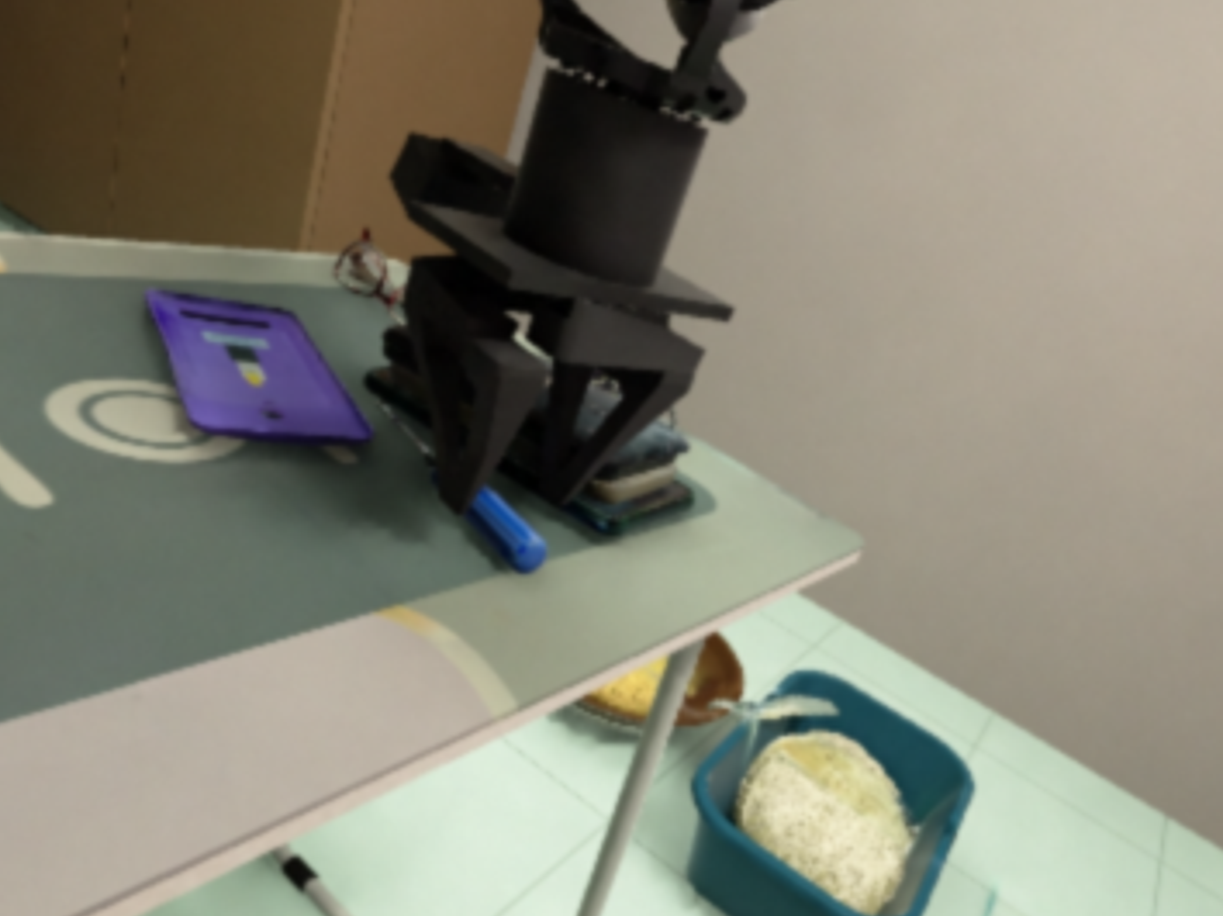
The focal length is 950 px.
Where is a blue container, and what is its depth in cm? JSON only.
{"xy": [806, 793], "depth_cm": 108.7}
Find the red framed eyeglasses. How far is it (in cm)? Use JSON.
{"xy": [367, 260], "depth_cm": 59.0}
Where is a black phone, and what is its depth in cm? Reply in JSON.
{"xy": [640, 506], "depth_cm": 43.2}
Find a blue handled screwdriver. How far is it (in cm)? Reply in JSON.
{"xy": [488, 523], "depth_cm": 37.3}
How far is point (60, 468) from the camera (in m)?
0.33
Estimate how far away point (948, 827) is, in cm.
106.8
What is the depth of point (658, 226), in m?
0.32
